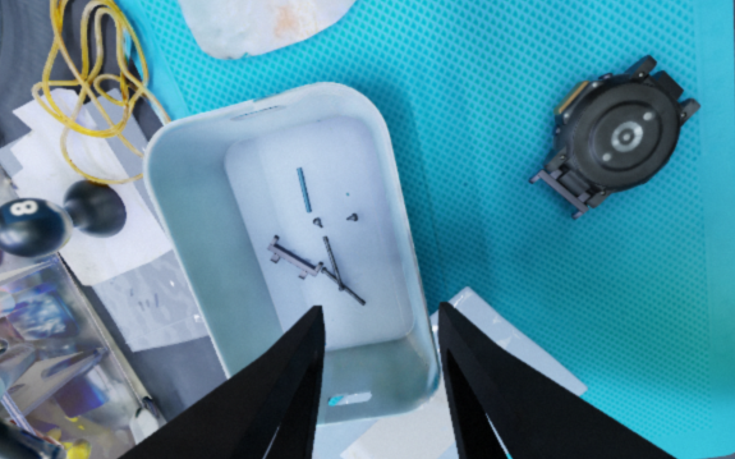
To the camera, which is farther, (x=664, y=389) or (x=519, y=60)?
(x=664, y=389)

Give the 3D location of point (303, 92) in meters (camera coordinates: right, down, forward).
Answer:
(-0.020, -0.044, 0.108)

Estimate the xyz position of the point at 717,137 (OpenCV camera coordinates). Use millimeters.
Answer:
(148, -39, 136)

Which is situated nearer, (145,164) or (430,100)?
(145,164)

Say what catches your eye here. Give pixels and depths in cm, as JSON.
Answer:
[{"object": "yellow rubber bands", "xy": [120, 19], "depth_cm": 14.0}, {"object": "black eight-ball knob", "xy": [45, 220], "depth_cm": 13.8}, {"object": "white paper slip", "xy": [85, 262], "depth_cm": 18.2}, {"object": "grey blue parts tray", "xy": [229, 173], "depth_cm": 15.8}]

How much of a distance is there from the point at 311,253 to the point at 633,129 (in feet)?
0.476

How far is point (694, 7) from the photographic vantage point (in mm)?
123

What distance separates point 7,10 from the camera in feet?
0.492

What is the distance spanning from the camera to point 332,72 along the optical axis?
5.63 inches

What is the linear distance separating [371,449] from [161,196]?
172mm

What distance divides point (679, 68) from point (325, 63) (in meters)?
0.144

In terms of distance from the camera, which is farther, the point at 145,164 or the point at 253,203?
the point at 253,203

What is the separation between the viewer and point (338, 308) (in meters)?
0.175

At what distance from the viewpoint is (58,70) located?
0.512ft

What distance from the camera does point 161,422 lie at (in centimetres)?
22.3

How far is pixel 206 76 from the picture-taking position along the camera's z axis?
148mm

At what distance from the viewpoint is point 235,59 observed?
5.71 inches

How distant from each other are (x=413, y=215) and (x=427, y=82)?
0.193ft
